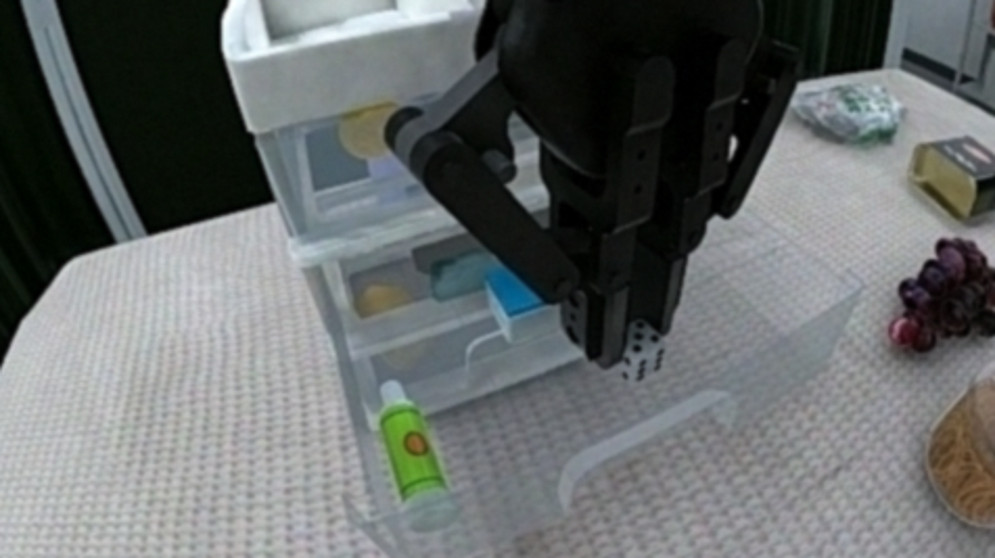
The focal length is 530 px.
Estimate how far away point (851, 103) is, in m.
0.505
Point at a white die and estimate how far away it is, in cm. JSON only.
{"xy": [642, 347], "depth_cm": 16.4}
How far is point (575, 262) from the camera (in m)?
0.138
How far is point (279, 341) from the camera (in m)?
0.352
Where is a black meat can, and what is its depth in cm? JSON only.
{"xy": [983, 176], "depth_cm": 34.6}
